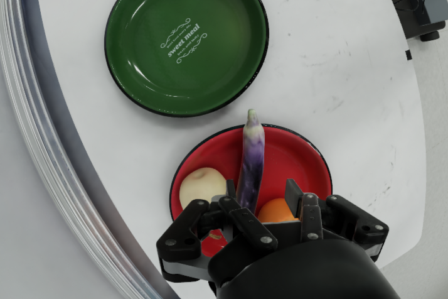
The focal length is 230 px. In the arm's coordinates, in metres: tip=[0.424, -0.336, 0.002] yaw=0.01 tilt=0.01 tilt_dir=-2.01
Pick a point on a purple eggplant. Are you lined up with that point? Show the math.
Purple eggplant: at (254, 173)
Spot straight below the gripper: (251, 164)
Gap right in the picture: about 0.005 m
Gap up in the picture: about -0.012 m
Picture right, in the arm's axes = (cos(yaw), sin(yaw)) = (cos(0.01), sin(0.01)) = (1.000, 0.010)
Picture up, in the arm's axes = (-sin(yaw), cos(yaw)) = (-0.010, 1.000)
Move = gap right * picture right + gap up * picture up = 0.005 * (1.000, 0.010) + (-0.012) * (-0.010, 1.000) = (0.005, -0.012) m
Goal = tip + move = (0.424, -0.336) + (0.005, -0.012) = (0.429, -0.348) m
Length of the move = sqrt(0.005^2 + (-0.012)^2) = 0.013 m
Lined up (within 0.02 m)? 0.013 < 0.02, so yes
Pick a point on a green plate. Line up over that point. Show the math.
Green plate: at (194, 56)
Spot straight below the gripper: (251, 164)
Gap right in the picture: about -0.072 m
Gap up in the picture: about 0.137 m
Picture right, in the arm's axes = (cos(yaw), sin(yaw)) = (cos(0.01), sin(0.01)) = (1.000, 0.010)
Picture up, in the arm's axes = (-sin(yaw), cos(yaw)) = (-0.010, 1.000)
Move = gap right * picture right + gap up * picture up = -0.072 * (1.000, 0.010) + 0.137 * (-0.010, 1.000) = (-0.073, 0.136) m
Goal = tip + move = (0.424, -0.336) + (-0.073, 0.136) = (0.351, -0.200) m
Length of the move = sqrt((-0.073)^2 + 0.136^2) = 0.154 m
Lined up to begin with (within 0.02 m)? 0.154 >= 0.02, so no
